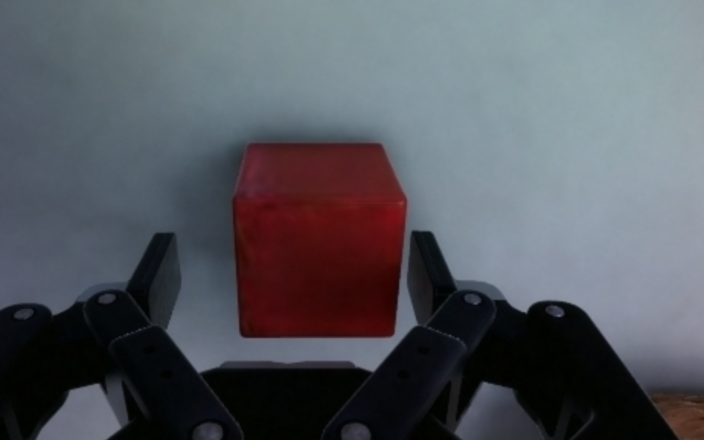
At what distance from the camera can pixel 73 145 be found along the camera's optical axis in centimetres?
18.6

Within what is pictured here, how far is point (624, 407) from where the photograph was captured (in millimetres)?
107

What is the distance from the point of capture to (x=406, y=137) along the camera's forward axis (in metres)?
0.197

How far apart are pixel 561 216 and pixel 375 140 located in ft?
0.265

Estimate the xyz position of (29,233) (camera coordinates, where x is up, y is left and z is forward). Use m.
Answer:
(-0.005, 0.126, 0.199)

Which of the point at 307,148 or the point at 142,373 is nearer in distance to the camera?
the point at 142,373

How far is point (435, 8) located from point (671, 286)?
0.156 meters

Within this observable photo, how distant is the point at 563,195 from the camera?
0.213 m

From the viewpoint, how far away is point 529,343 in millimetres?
133

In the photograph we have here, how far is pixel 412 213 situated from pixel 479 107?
1.83 inches

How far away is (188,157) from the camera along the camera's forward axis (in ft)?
0.629

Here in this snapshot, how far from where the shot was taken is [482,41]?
18.4 cm

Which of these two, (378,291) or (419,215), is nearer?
(378,291)

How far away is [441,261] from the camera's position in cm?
15.9

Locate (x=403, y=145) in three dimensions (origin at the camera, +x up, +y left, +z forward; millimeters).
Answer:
(27, -18, 198)

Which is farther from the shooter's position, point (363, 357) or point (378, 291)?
point (363, 357)

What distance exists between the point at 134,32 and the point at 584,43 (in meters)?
0.151
